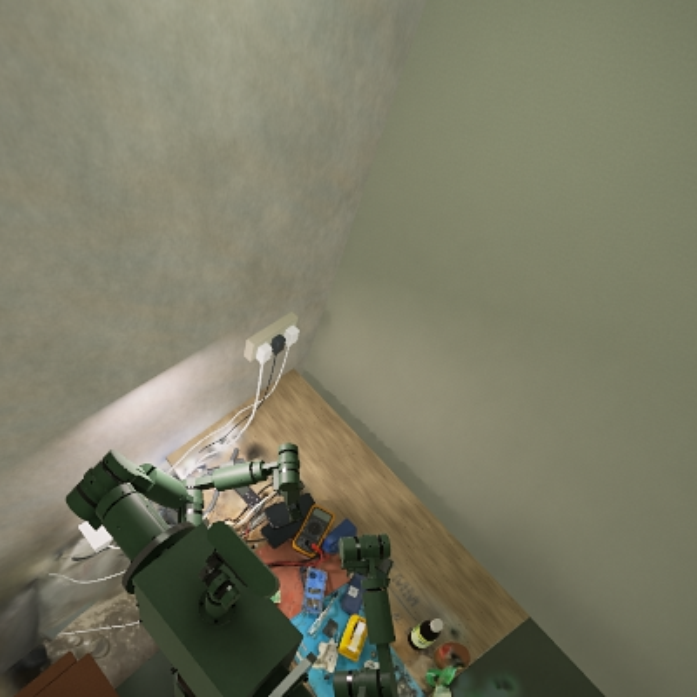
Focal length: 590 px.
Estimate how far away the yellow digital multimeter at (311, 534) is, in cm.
173.3
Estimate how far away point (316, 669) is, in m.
1.595
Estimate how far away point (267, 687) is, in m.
1.088
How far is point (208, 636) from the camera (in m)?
1.081
